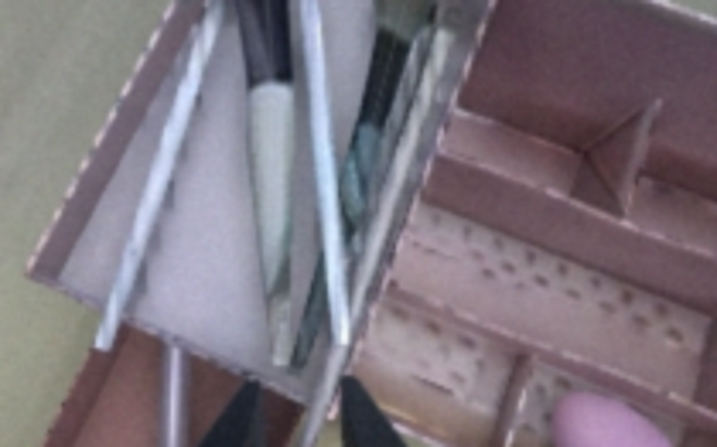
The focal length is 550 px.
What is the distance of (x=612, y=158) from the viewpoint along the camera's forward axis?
0.849 ft

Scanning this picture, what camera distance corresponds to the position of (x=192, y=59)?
0.183 meters

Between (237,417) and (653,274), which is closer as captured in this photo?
(237,417)

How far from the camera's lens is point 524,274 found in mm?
283

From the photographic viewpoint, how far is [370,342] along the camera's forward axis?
268mm

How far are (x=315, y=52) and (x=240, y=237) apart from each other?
2.65 inches

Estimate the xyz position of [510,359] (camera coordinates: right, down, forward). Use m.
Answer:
(0.069, 0.064, 0.273)

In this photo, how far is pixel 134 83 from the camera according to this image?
0.171 metres

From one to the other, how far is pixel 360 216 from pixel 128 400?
0.486 feet

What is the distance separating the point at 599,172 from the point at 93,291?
222 mm

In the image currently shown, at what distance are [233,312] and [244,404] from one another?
0.285 ft

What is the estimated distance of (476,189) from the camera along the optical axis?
243mm

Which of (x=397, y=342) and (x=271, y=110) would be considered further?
(x=397, y=342)

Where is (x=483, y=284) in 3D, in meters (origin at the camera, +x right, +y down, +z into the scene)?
(0.058, 0.029, 0.280)

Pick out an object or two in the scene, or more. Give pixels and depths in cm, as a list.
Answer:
- long whitish rod [322,155]: 17.2 cm

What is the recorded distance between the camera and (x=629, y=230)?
22.3cm

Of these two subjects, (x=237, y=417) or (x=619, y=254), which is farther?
(x=619, y=254)

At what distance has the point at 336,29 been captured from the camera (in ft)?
0.660
